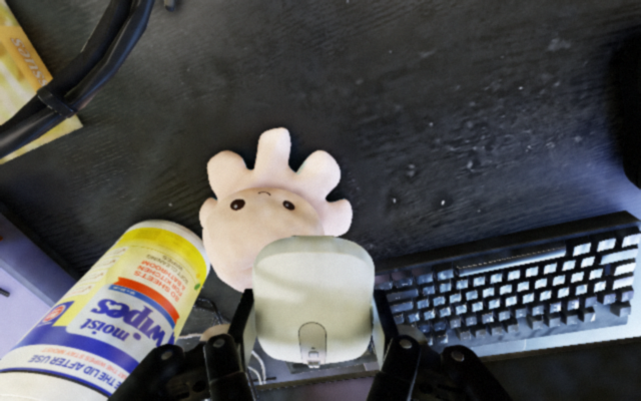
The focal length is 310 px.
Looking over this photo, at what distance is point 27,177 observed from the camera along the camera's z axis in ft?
1.122

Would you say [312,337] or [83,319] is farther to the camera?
[83,319]

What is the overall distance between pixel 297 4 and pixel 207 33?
0.081 m

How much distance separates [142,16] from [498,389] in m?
0.162

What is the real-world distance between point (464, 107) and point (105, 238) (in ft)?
1.405

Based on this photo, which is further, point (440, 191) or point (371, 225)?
point (371, 225)

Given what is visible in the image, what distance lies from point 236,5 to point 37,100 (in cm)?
20.8

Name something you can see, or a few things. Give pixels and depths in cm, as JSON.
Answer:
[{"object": "white mouse", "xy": [314, 323], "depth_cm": 14.6}]

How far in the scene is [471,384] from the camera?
0.352ft

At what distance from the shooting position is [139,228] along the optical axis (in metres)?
0.347

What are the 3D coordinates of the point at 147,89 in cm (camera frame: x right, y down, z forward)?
(-16.1, -10.3, 29.2)

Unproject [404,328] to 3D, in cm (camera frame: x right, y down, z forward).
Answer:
(3.8, 5.8, 14.1)

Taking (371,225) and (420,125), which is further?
(371,225)

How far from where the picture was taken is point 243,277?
0.838 feet

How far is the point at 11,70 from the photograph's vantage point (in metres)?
0.250

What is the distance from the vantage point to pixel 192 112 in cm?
30.2

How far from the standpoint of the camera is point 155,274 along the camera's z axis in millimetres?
299

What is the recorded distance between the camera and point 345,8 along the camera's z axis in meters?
0.256
